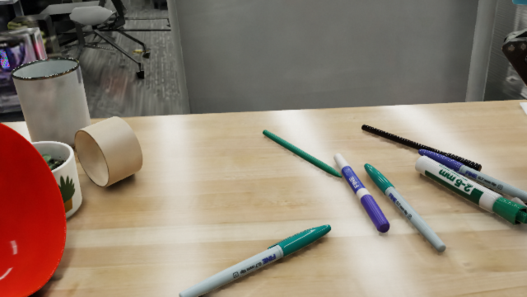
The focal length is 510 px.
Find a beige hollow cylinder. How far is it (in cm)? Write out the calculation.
Location: (102, 164)
Edge pixels: (96, 123), (121, 179)
Size in the image = sqrt((121 - 96)^2 + (179 - 123)^2) = 61 px
True size: about 6.2 cm
Distance = focal length * true size / size in the image = 510 * 6.2 / 61 = 51.8 cm
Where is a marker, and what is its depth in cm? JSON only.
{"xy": [258, 258], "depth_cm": 40.4}
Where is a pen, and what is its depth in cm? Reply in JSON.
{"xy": [509, 190], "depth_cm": 47.7}
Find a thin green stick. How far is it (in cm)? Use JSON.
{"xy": [331, 172], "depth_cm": 52.9}
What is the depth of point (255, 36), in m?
1.828
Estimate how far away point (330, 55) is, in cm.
167.6
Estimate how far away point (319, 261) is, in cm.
41.4
